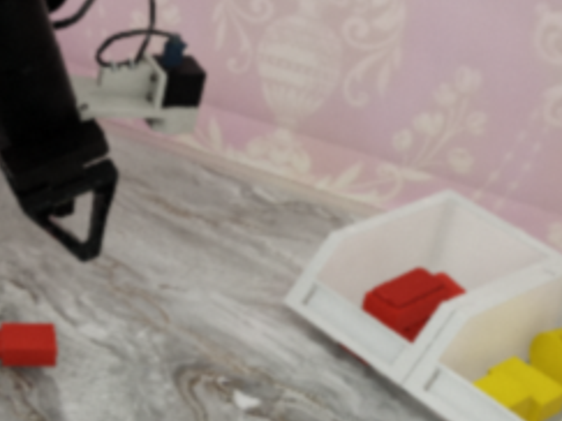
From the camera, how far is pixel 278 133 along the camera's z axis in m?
1.24

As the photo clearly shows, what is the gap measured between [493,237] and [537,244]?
3.7cm

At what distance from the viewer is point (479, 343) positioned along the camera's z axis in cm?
96.6

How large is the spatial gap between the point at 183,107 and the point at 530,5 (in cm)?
36.6

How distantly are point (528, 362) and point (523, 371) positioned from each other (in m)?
0.06

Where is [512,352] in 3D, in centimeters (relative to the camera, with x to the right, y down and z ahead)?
(17.3, 10.7, 101.3)

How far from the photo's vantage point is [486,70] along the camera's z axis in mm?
1149

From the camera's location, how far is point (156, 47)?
4.112ft

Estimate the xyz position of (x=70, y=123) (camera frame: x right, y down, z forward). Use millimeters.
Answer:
(-135, -56, 841)

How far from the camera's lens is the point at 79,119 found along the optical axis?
846 millimetres

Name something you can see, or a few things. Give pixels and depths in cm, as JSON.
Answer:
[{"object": "small red toy brick", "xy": [33, 345], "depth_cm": 92.1}]

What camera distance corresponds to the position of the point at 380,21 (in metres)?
1.17

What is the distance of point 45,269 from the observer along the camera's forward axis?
3.406 feet

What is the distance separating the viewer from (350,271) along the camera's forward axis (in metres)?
1.03

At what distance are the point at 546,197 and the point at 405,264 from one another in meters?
0.17
